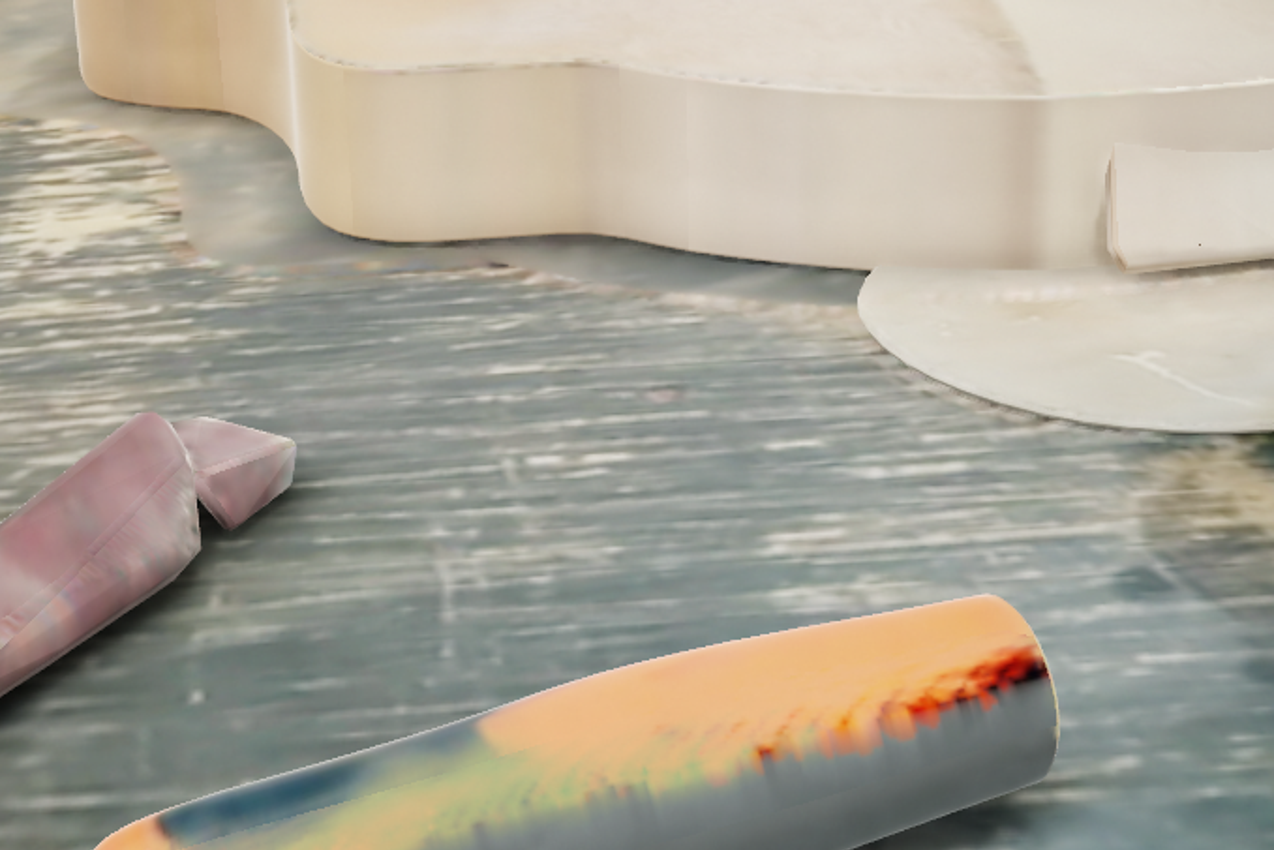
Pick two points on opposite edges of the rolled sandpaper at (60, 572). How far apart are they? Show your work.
Real size ≈ 2.4 cm
Endpoints: (13, 513), (104, 627)
Apparent size = √((104 − 13)² + (627 − 513)²) = 146 px
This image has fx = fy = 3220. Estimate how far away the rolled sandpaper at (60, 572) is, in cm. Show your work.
Distance from the camera = focal length × real size ÷ apparent size = 3220 × 2.4 ÷ 146 = 52.9 cm
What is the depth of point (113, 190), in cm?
70.3
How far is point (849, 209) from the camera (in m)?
0.64
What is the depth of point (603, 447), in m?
0.57
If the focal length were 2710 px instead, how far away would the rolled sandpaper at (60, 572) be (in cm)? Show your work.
Distance from the camera = focal length × real size ÷ apparent size = 2710 × 2.4 ÷ 146 = 44.5 cm
